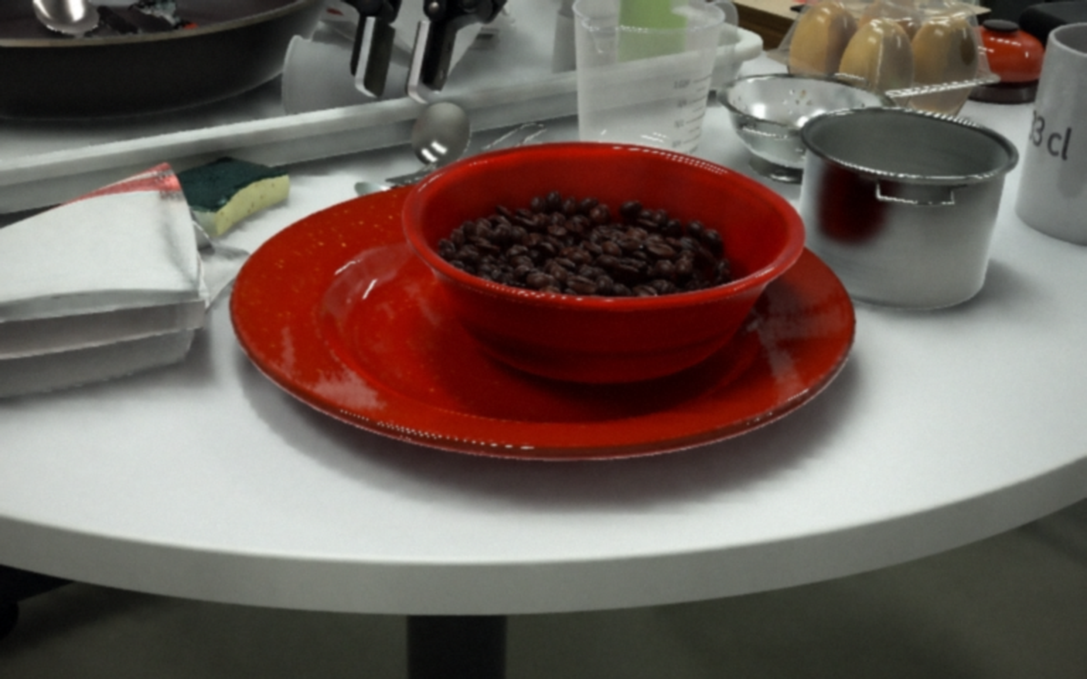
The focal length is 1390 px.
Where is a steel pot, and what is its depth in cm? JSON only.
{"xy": [926, 217], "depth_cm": 60.4}
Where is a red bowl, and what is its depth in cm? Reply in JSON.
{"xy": [504, 177], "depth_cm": 62.1}
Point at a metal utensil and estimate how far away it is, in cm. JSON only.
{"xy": [447, 139], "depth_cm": 77.2}
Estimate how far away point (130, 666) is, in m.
1.468
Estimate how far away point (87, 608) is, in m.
1.549
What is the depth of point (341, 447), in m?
0.509
